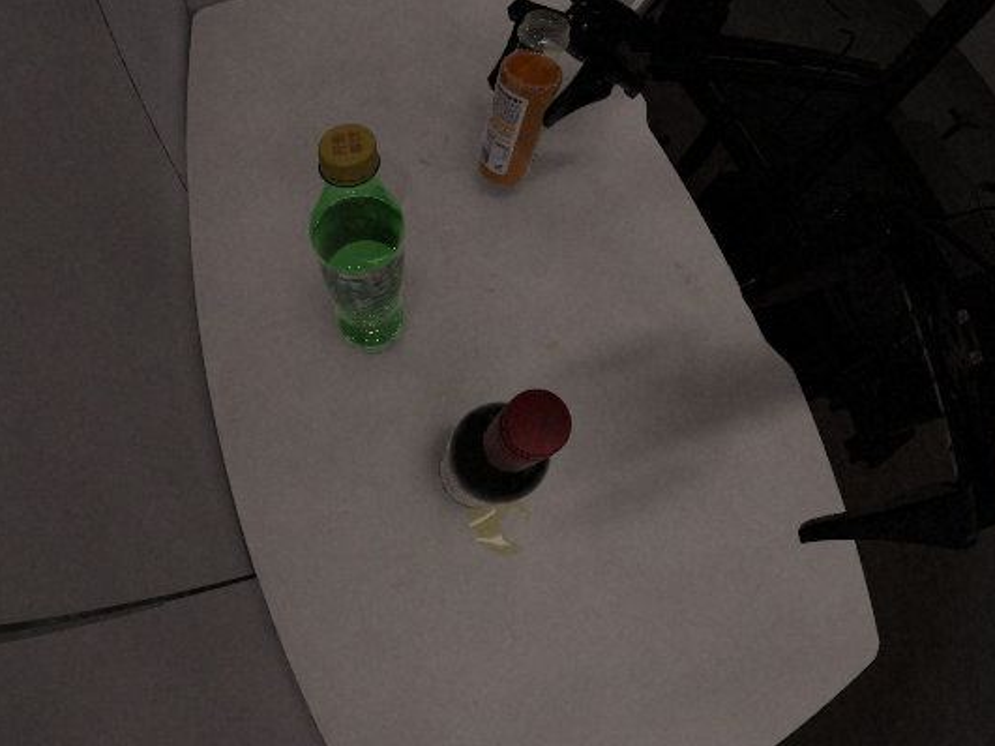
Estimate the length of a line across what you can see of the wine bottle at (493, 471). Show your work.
Actual size ≈ 5.5 cm
Edges: (457, 425), (516, 500)
Apparent size = sqrt((516 - 457)^2 + (500 - 425)^2) = 95 px
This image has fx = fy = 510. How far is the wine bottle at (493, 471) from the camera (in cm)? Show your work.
Distance from the camera = focal length * actual size / apparent size = 510 * 5.5 / 95 = 29.5 cm
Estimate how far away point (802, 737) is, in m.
1.05
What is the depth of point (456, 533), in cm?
41.1
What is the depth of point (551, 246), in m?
0.52
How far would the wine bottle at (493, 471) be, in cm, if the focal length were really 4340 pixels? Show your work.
Distance from the camera = focal length * actual size / apparent size = 4340 * 5.5 / 95 = 251.3 cm
